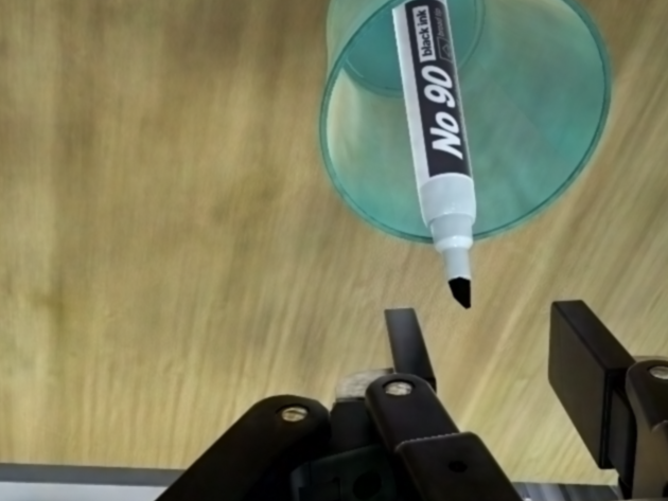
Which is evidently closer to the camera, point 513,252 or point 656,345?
point 513,252

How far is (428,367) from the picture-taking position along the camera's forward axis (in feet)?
0.45

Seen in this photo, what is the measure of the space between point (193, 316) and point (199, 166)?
0.08 metres

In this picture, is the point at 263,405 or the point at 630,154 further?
the point at 630,154

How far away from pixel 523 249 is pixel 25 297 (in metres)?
0.22

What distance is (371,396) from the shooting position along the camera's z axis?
0.401 feet

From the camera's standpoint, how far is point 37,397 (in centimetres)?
34.1

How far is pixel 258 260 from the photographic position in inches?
12.18

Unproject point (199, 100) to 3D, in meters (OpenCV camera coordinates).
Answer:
(-0.049, -0.055, 0.264)

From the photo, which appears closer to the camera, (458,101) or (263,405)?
(263,405)

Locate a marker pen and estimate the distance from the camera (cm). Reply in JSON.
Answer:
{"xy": [425, 103], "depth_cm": 21.3}

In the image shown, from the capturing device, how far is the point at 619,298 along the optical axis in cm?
34.8

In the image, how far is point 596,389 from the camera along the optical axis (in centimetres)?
13.7

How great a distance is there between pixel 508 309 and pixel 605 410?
213 mm

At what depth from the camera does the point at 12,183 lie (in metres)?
0.28

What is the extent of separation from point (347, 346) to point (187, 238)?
9.6 centimetres

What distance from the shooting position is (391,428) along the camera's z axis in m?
0.11

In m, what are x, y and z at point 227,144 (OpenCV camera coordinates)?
(-0.040, -0.040, 0.276)
